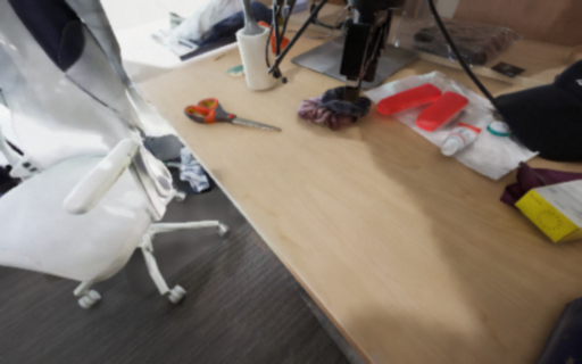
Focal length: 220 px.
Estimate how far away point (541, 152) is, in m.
0.312
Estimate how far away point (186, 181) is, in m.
1.376
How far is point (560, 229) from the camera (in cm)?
22.5
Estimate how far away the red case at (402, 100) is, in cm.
41.0
